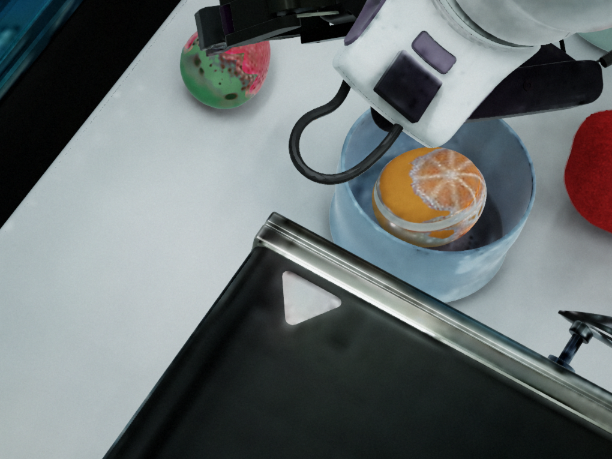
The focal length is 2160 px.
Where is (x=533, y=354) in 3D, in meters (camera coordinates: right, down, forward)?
(0.102, 0.056, 0.968)

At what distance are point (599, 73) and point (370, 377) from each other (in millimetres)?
203

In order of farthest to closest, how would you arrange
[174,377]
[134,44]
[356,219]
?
[134,44], [356,219], [174,377]

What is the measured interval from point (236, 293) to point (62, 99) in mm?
500

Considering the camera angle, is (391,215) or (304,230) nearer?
(304,230)

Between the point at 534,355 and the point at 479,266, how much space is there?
0.233 metres

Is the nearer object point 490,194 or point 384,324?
point 384,324

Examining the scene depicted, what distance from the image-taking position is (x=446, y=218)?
1.210m

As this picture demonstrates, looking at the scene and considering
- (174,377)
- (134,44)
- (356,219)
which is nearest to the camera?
(174,377)

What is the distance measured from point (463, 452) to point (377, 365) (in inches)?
2.15

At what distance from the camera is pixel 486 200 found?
1268mm

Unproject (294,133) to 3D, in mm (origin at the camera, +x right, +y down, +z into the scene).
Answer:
(-5, -44, 977)

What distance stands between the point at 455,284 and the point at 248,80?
0.172 m

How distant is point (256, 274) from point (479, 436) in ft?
0.407

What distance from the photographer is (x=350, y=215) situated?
1197mm

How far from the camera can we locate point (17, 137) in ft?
4.533

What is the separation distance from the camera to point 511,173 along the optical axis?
1244 millimetres

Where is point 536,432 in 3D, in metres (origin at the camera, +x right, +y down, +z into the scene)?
(0.101, 0.089, 0.946)

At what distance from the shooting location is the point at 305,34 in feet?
3.597

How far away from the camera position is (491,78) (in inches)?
38.44

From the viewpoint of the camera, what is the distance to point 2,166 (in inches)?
54.34

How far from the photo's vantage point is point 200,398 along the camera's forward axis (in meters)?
0.931

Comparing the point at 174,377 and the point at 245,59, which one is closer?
the point at 174,377
